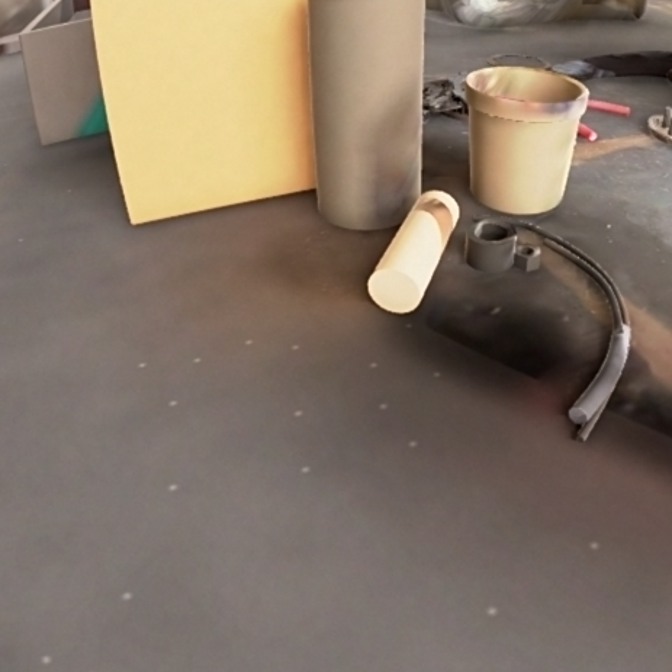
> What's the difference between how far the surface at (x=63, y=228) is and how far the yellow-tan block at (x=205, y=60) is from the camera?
0.083 meters
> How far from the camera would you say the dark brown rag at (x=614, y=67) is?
0.780 meters
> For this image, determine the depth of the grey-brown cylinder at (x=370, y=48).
0.375 meters
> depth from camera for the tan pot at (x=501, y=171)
0.453 meters
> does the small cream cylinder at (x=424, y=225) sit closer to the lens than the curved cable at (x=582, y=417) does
no
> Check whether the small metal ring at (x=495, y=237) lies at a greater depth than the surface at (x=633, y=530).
yes
